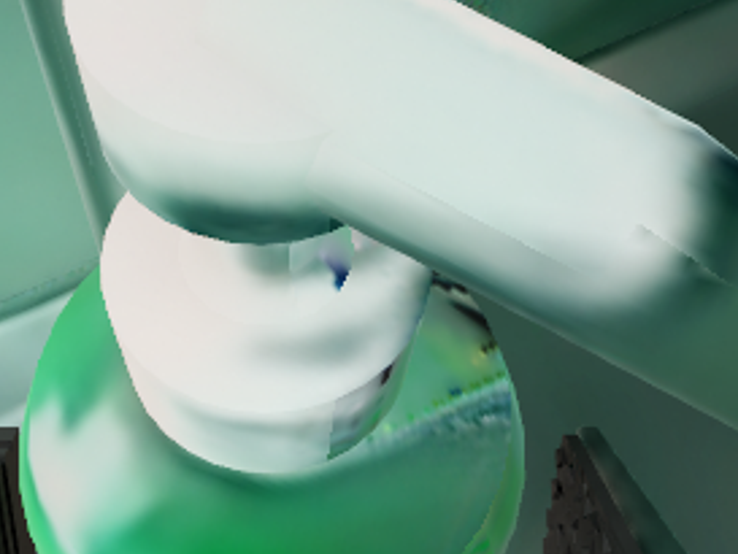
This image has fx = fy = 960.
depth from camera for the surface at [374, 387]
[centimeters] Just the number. 8.7
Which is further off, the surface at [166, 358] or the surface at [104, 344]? surface at [104, 344]
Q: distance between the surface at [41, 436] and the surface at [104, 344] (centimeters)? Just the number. 1.4
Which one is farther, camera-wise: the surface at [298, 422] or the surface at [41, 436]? surface at [41, 436]
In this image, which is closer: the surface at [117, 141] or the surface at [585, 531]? surface at [117, 141]
